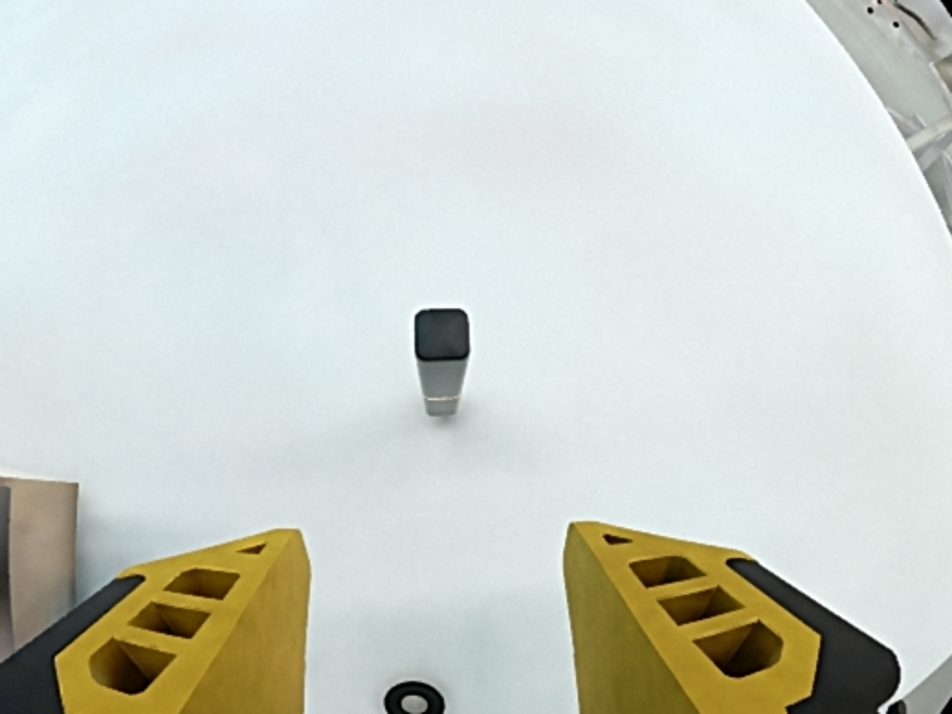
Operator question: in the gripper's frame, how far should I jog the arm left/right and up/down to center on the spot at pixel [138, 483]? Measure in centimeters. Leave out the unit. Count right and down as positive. -15.4, +7.2
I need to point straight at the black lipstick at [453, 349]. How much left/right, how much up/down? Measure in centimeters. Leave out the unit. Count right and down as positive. +0.6, -2.4
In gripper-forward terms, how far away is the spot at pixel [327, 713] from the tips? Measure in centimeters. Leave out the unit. 2.1
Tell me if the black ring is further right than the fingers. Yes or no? no
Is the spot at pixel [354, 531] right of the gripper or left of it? left
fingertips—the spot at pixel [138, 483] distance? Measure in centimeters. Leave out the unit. 19.3
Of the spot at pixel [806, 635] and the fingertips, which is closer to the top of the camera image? the fingertips
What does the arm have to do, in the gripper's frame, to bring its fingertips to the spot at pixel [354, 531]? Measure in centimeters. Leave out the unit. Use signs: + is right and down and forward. -3.7, +8.2, +8.2
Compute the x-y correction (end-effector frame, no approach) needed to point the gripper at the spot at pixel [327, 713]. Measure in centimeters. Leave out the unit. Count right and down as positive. -5.4, +15.4
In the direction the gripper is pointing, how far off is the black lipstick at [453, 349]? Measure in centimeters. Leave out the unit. 4.3
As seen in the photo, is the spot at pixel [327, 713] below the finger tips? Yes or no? yes
